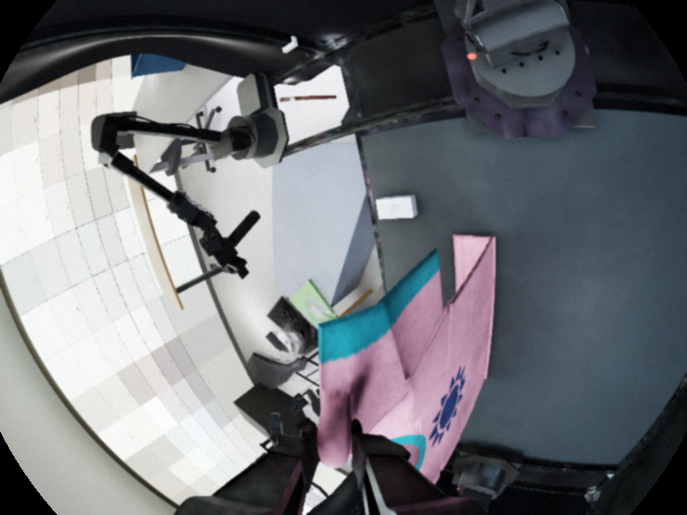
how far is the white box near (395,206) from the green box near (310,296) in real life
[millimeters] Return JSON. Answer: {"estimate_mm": 1071}
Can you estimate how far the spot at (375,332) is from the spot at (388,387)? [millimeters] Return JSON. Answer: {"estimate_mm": 38}
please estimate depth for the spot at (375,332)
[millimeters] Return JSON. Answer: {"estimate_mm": 113}
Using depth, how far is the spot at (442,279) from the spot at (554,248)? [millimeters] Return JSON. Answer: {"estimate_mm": 211}
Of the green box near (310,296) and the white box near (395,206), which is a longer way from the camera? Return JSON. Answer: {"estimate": "green box"}
